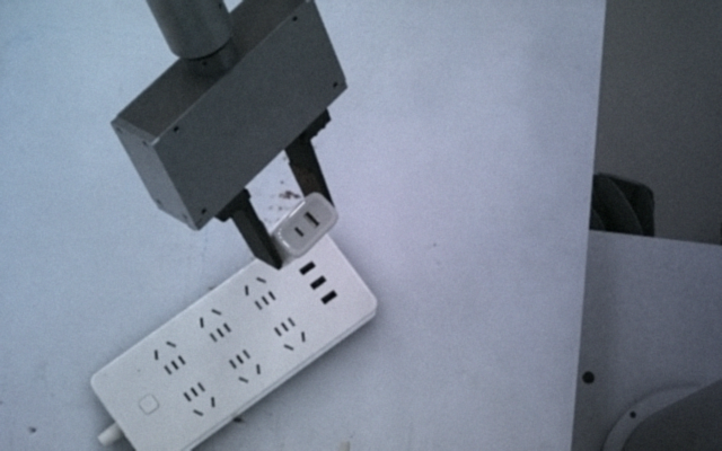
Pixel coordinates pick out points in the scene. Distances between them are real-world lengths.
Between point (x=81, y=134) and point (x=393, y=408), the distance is 0.33 m.
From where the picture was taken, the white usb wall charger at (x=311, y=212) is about 1.20 m away.
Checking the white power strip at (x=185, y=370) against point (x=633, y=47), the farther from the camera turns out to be point (x=633, y=47).
